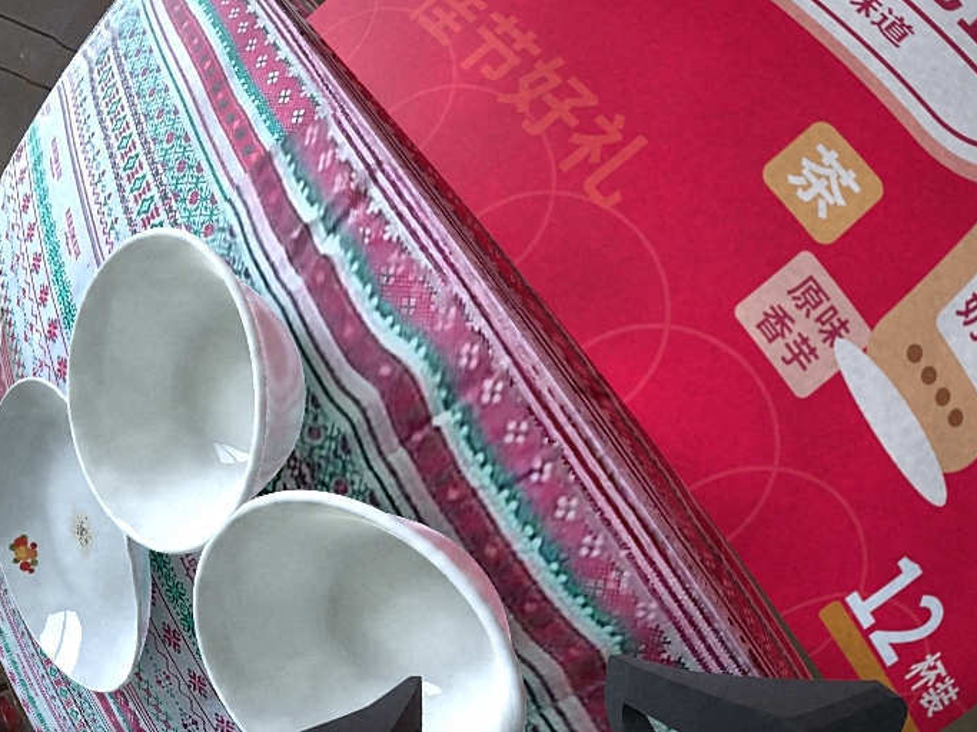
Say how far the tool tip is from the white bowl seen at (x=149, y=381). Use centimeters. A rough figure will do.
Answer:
18 cm
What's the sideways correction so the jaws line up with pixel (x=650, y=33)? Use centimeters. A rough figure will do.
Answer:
Right 5 cm
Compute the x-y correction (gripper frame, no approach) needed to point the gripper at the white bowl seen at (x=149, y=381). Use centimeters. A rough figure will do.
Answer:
Left 14 cm, up 7 cm
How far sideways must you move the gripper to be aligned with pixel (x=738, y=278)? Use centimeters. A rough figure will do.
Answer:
Right 7 cm
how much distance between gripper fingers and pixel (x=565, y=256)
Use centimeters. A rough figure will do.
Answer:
13 cm
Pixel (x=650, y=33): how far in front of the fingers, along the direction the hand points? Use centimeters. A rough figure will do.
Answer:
5 cm
